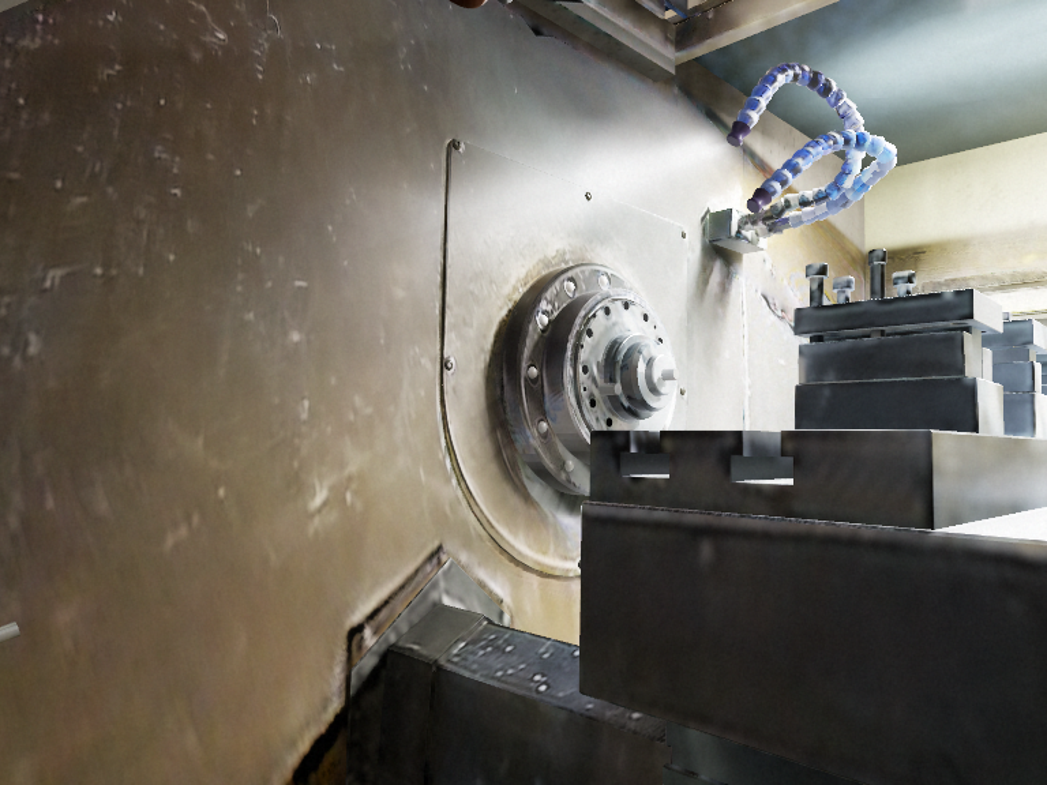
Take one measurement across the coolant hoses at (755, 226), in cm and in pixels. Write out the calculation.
Real span ≈ 9.6 cm
Endpoints: (709, 237), (801, 216)
Span in pixels = √((801 − 709)² + (237 − 216)²) = 94 px
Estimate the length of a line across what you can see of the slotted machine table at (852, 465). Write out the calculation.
Real span ≈ 2.9 cm
Endpoints: (852, 429), (852, 522)
Span in pixels = 522 − 429 = 93 px
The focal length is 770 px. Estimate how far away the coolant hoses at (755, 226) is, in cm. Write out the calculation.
Distance from the camera = focal length × real span ÷ span in pixels = 770 × 9.6 ÷ 94 = 78.6 cm
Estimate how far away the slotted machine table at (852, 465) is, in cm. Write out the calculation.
Distance from the camera = focal length × real span ÷ span in pixels = 770 × 2.9 ÷ 93 = 24.0 cm
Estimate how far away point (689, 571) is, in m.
0.28
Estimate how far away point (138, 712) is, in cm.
40.4
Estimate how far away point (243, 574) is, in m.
0.45
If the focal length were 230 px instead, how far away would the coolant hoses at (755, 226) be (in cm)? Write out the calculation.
Distance from the camera = focal length × real span ÷ span in pixels = 230 × 9.6 ÷ 94 = 23.5 cm
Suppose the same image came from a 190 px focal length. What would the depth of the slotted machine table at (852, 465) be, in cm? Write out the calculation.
Distance from the camera = focal length × real span ÷ span in pixels = 190 × 2.9 ÷ 93 = 5.9 cm
